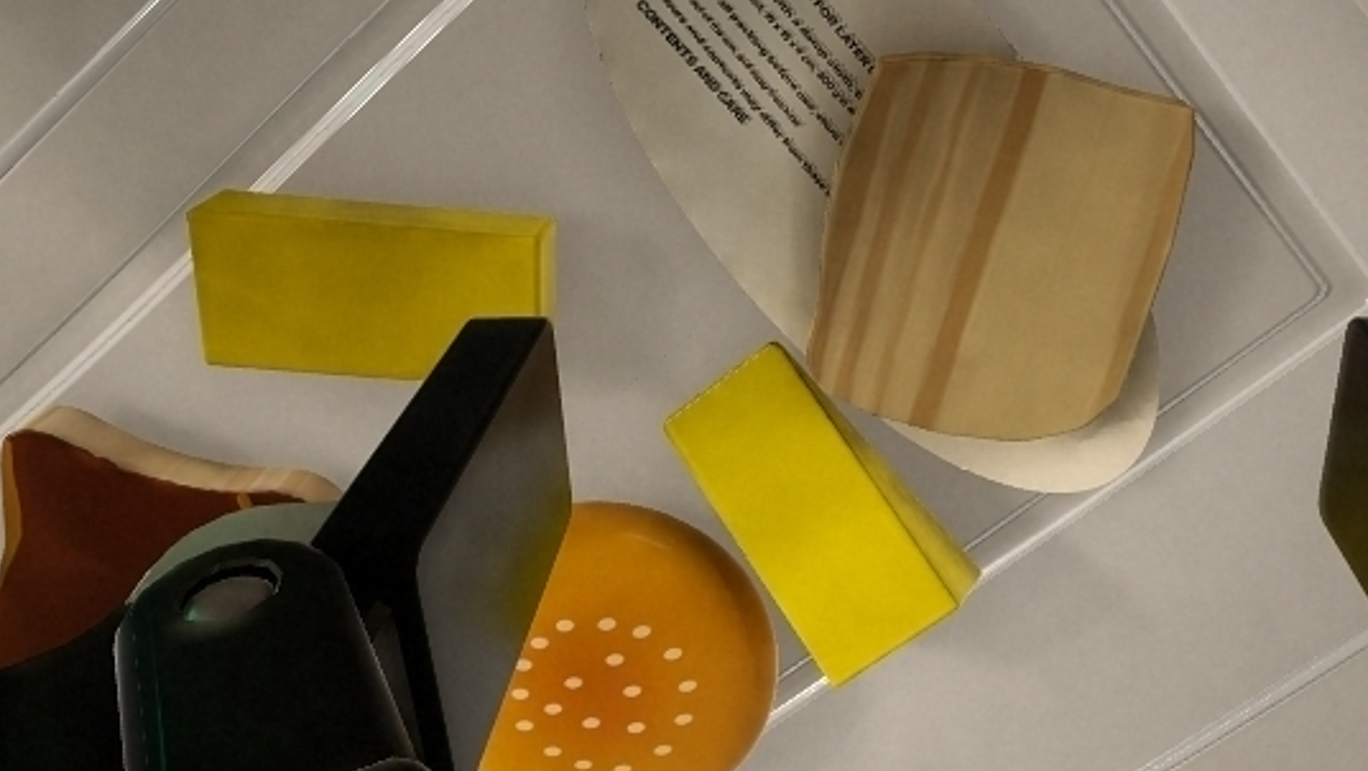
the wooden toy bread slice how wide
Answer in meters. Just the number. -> 0.060
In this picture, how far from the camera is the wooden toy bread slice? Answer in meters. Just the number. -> 0.216
